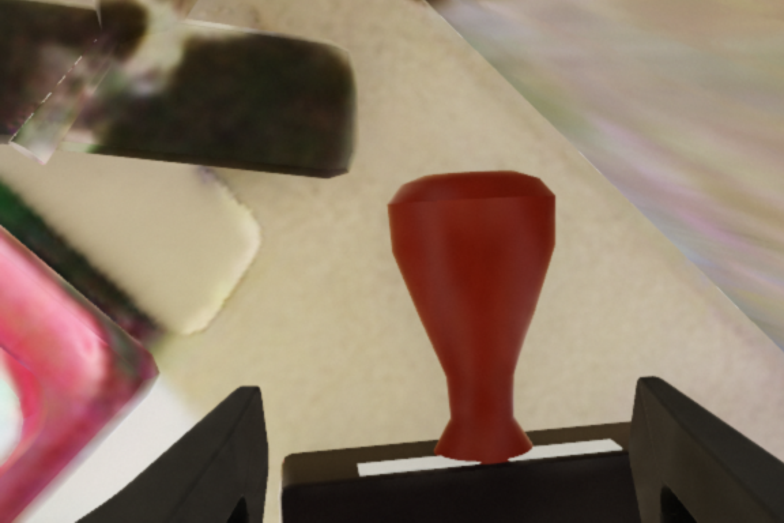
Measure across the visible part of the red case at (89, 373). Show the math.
Physical size ≈ 2.1 cm
Edge pixels: (32, 373), (160, 373)
Size in pixels = 160 - 32 = 128 px
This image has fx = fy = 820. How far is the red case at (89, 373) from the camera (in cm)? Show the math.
Distance = focal length × physical size / size in pixels = 820 × 2.1 / 128 = 13.5 cm
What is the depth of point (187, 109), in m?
0.151
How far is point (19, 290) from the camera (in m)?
0.140
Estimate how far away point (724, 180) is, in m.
0.135
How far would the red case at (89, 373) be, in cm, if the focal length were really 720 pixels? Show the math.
Distance = focal length × physical size / size in pixels = 720 × 2.1 / 128 = 11.8 cm
